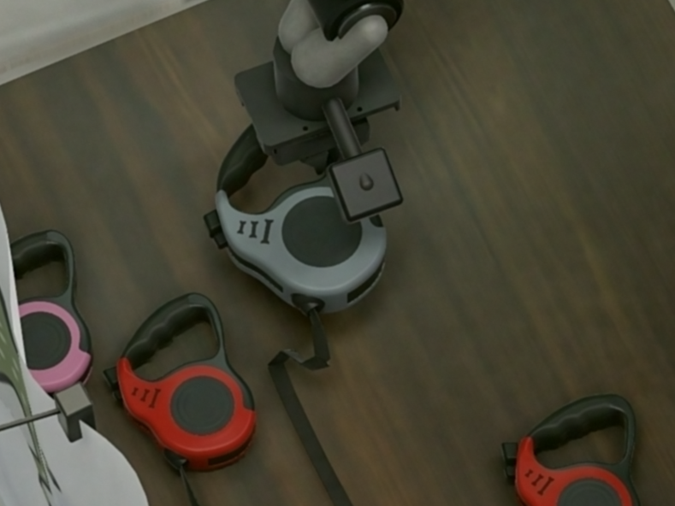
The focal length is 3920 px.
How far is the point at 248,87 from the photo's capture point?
8.881 ft

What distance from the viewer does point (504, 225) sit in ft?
9.334

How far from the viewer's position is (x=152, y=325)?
2.779 meters

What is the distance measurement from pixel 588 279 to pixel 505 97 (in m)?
0.160

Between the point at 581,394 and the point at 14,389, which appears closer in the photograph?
the point at 14,389

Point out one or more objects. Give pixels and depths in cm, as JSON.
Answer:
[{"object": "grey retractable leash", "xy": [334, 274], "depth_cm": 271.4}, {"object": "red retractable leash", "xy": [193, 396], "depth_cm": 275.1}]

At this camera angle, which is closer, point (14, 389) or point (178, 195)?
point (14, 389)

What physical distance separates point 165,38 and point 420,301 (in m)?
0.287

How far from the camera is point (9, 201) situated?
9.374 feet

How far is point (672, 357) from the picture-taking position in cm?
279.8

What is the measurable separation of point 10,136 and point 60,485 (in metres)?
1.034

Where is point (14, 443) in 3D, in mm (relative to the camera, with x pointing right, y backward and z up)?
(-172, -2078, -101)

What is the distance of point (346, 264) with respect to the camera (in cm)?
271.8

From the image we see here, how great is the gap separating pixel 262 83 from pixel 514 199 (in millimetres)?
245

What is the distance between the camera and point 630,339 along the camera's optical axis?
2.804m

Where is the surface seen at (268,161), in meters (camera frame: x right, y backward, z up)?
(-0.051, -2.869, 0.067)

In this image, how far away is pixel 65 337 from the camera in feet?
9.094
